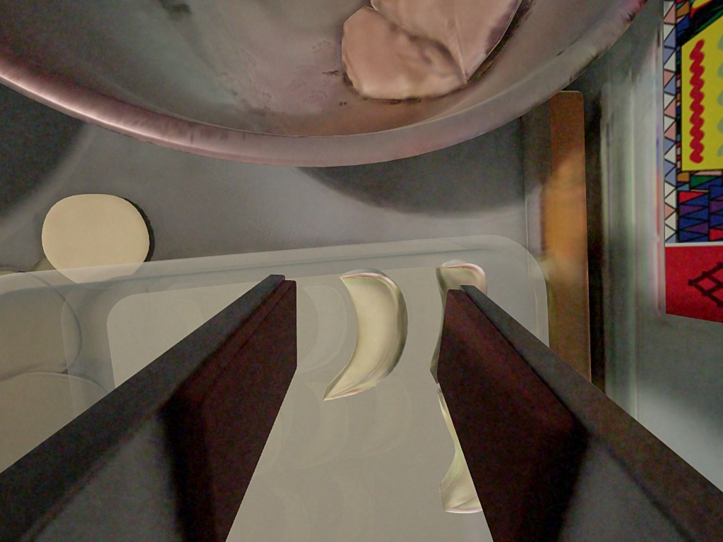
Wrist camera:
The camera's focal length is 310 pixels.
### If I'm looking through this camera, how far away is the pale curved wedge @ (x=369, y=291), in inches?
Somewhere near 5.4 inches.

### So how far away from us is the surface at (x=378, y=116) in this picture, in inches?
The surface at (x=378, y=116) sits about 7.0 inches away.

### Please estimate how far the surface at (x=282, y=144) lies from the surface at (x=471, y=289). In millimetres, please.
Close to 68 millimetres.

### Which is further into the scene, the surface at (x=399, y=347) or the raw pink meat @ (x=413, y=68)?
The raw pink meat @ (x=413, y=68), it's more distant.

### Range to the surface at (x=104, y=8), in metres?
Close to 0.153 metres.

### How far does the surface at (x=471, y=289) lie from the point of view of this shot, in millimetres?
Estimated at 68 millimetres.

